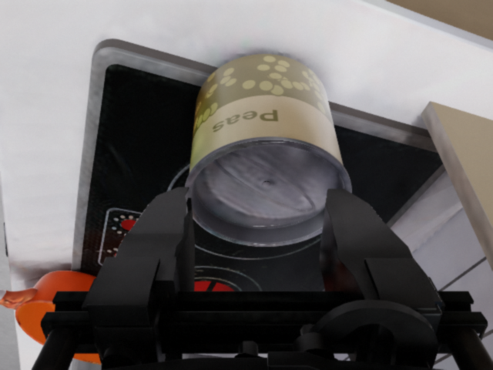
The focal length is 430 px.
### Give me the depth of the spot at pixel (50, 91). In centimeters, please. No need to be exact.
Looks like 20cm.

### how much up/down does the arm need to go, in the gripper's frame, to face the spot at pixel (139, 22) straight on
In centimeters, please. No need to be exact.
About 5cm up.

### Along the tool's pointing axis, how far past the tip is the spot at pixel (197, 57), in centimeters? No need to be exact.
Estimated 8cm.

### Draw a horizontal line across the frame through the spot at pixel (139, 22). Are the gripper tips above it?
No.

